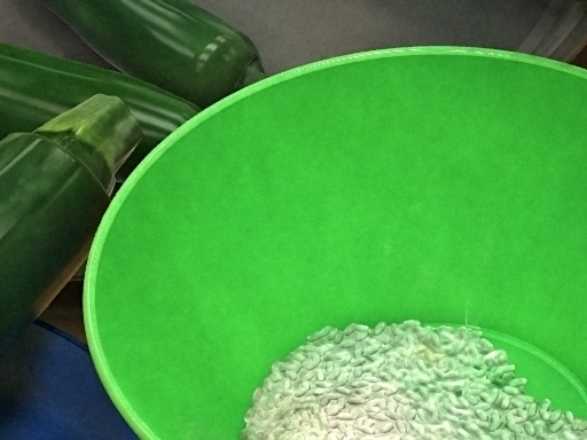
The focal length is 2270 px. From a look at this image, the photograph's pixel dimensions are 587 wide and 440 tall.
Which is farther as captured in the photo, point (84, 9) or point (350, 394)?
point (84, 9)

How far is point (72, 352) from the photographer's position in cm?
57.3

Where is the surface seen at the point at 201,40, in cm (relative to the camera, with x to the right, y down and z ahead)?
(-2.6, -5.1, 64.1)

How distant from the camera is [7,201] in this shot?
554mm

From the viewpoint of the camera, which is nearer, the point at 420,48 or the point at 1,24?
the point at 420,48

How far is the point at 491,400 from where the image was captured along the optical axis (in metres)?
0.57

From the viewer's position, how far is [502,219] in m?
0.58

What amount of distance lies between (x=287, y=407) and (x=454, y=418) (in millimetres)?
42

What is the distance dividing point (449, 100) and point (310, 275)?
57 millimetres

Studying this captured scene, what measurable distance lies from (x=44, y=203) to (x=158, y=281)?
0.114 ft

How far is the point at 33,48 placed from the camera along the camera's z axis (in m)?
0.69

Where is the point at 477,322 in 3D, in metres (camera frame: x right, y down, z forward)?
(0.048, 0.027, 0.589)

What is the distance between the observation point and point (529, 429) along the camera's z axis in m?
0.56

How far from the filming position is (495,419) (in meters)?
0.56

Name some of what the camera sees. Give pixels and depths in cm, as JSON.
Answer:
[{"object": "green bowl", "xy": [463, 212], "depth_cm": 58.5}]

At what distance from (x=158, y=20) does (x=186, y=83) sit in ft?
0.07

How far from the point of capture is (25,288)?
1.812 ft

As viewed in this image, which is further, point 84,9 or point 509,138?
point 84,9
